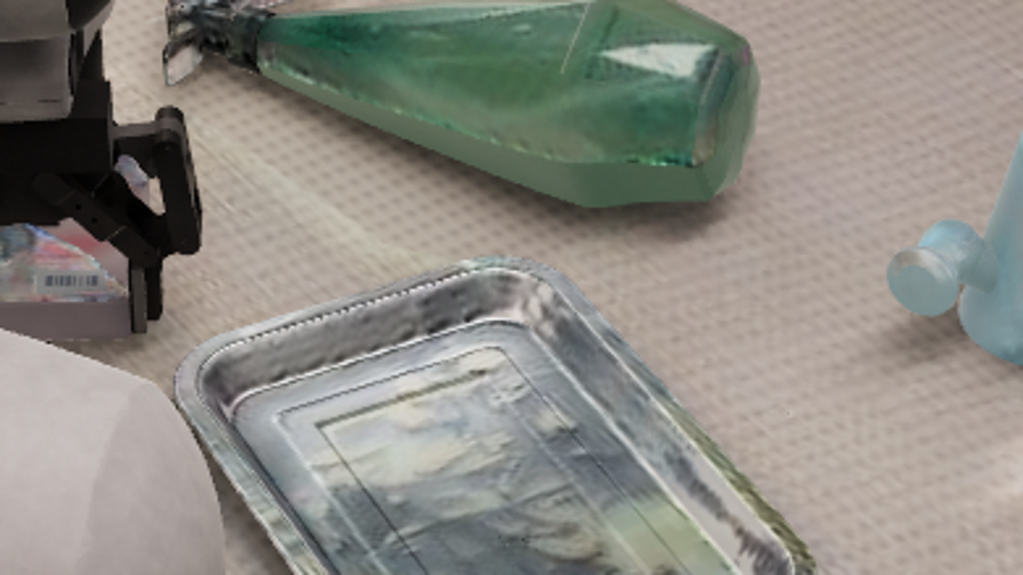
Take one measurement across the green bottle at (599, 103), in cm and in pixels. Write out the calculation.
Actual size ≈ 21.0 cm
Endpoints: (323, 103), (758, 103)
Apparent size = 758 - 323 = 435 px
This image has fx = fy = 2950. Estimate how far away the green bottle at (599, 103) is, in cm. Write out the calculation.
Distance = focal length * actual size / apparent size = 2950 * 21.0 / 435 = 142.4 cm
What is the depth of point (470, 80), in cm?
132.8
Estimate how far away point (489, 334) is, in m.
1.280
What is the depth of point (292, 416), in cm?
123.8
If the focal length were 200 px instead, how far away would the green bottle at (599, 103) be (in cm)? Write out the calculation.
Distance = focal length * actual size / apparent size = 200 * 21.0 / 435 = 9.7 cm
